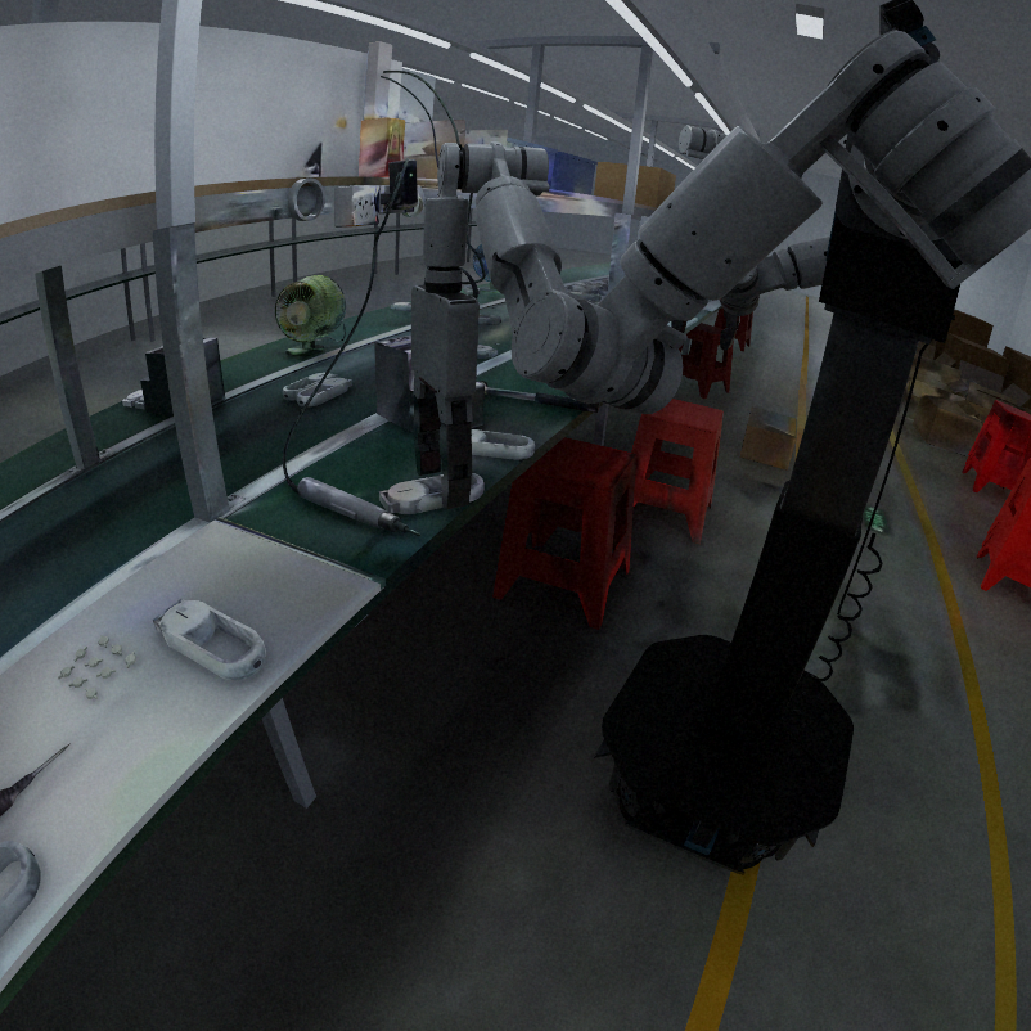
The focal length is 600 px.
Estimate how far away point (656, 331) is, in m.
0.482
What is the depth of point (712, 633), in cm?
188.0
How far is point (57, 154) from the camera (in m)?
0.465
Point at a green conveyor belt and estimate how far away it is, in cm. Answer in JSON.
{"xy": [59, 558], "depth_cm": 68.5}
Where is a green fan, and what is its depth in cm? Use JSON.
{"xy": [322, 305], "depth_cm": 139.8}
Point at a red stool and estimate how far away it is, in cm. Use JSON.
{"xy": [567, 495], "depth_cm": 165.8}
